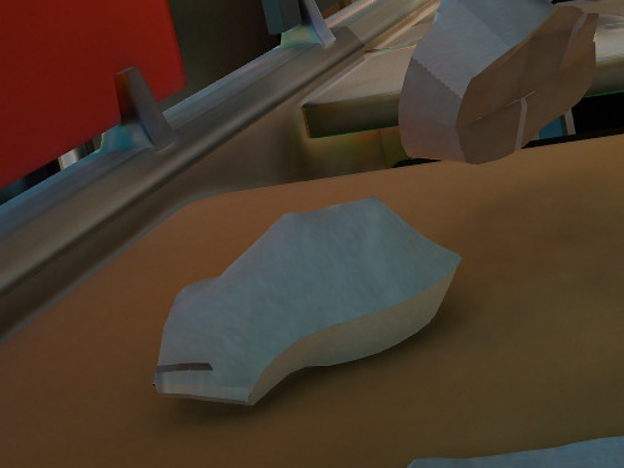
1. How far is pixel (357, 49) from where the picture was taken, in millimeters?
Around 1900 mm.
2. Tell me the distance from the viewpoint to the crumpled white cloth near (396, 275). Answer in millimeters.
Depth: 817 mm.
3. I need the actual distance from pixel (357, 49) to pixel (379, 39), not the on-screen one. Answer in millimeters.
The distance is about 129 mm.
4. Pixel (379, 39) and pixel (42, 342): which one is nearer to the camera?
Pixel (42, 342) is in front.
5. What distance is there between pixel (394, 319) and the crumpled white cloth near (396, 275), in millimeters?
Looks like 24 mm.
